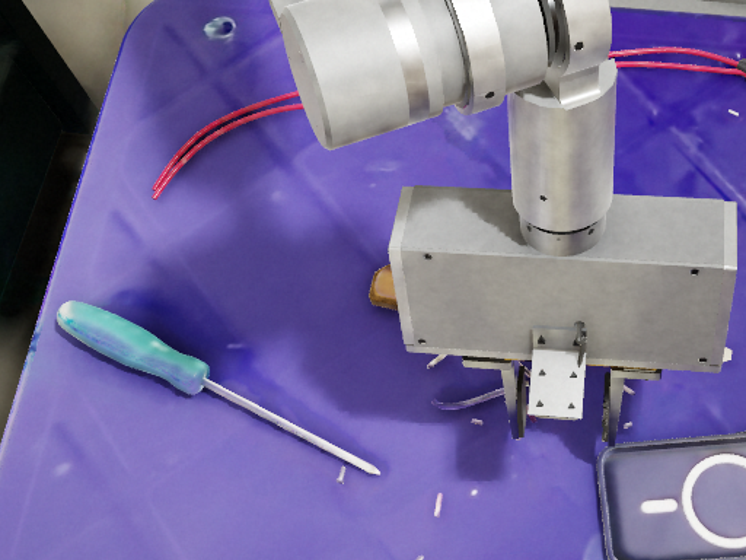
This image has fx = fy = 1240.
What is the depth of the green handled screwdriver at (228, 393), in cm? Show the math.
True size: about 23.8 cm
Edge pixels: (59, 309), (377, 468)
Apparent size = sqrt((377 - 59)^2 + (468 - 309)^2) = 356 px
Depth = focal length * true size / apparent size = 1240 * 23.8 / 356 = 82.9 cm
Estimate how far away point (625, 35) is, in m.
0.88
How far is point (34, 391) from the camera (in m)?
0.83
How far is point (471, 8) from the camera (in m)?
0.46
